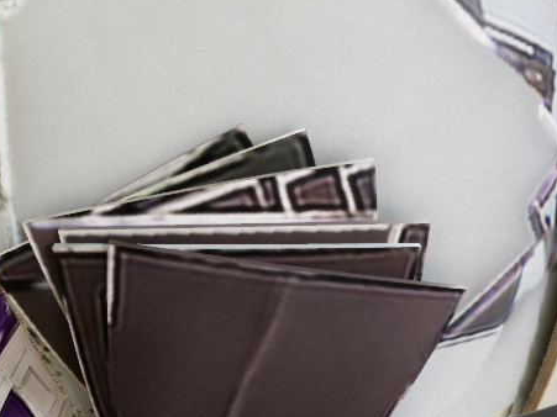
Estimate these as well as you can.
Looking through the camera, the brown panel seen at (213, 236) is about 8 centimetres away.
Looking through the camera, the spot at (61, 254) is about 7 centimetres away.
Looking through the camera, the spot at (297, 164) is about 8 centimetres away.
